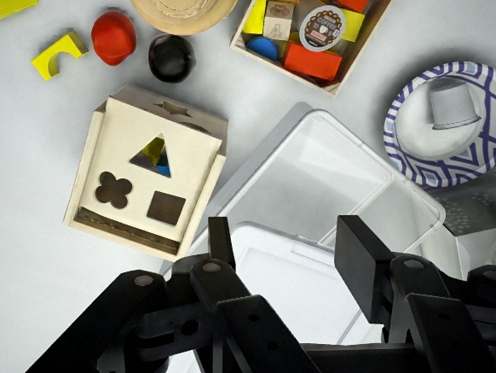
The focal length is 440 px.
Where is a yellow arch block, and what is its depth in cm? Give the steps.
Pixel: (48, 62)
Endpoints: (38, 71), (81, 39)
Apparent size = sqrt((81 - 38)**2 + (71 - 39)**2) = 54 px
Physical size ~ 6.5 cm
Depth = focal length * physical size / apparent size = 440 * 6.5 / 54 = 53.0 cm
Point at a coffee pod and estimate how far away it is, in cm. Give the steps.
Pixel: (308, 14)
Endpoints: (307, 48), (326, 4)
Apparent size = sqrt((326 - 307)**2 + (48 - 4)**2) = 48 px
Physical size ~ 4.8 cm
Depth = focal length * physical size / apparent size = 440 * 4.8 / 48 = 44.0 cm
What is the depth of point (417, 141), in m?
0.553
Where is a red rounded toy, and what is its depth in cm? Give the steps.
Pixel: (118, 45)
Endpoints: (96, 19), (131, 54)
Apparent size = sqrt((131 - 96)**2 + (54 - 19)**2) = 49 px
Physical size ~ 5.6 cm
Depth = focal length * physical size / apparent size = 440 * 5.6 / 49 = 50.3 cm
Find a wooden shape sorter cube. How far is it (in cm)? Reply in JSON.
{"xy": [167, 227], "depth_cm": 48.2}
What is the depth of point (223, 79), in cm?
54.9
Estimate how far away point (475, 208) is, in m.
0.489
